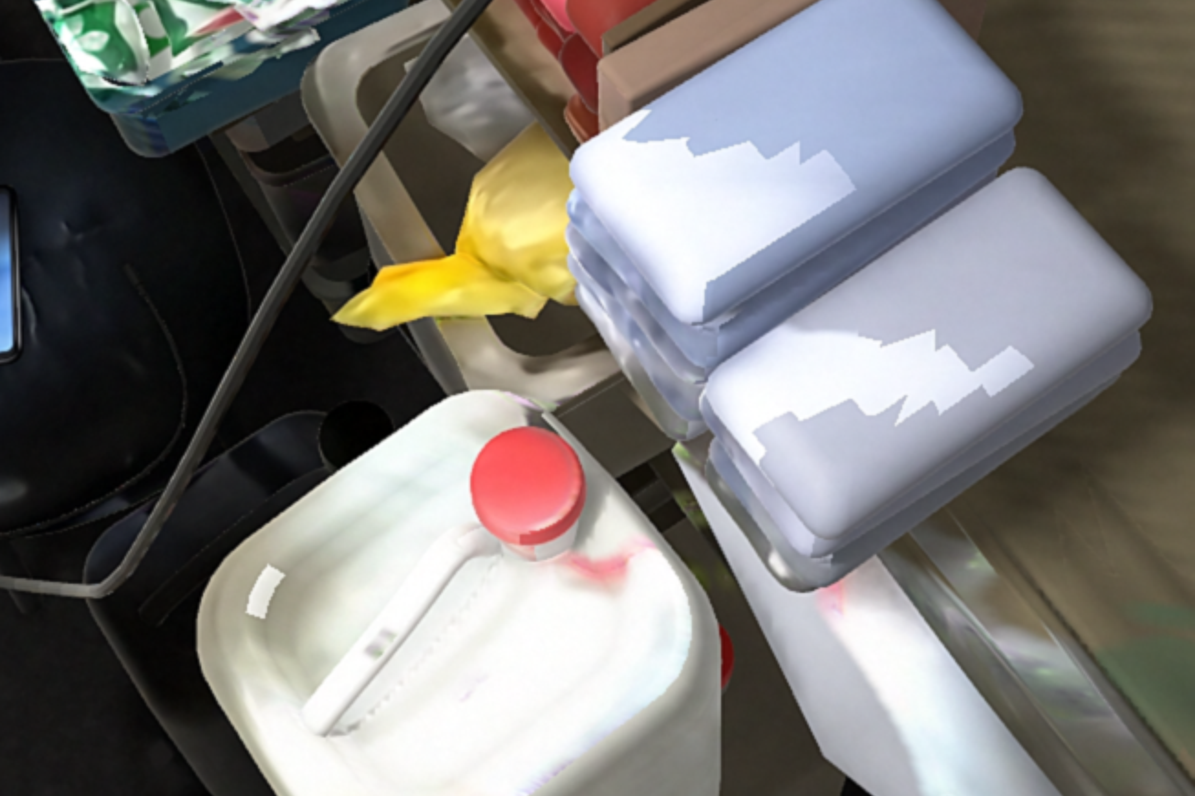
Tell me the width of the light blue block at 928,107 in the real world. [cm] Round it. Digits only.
11
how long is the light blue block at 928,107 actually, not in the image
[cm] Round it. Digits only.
21
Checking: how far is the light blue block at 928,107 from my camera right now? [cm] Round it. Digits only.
112
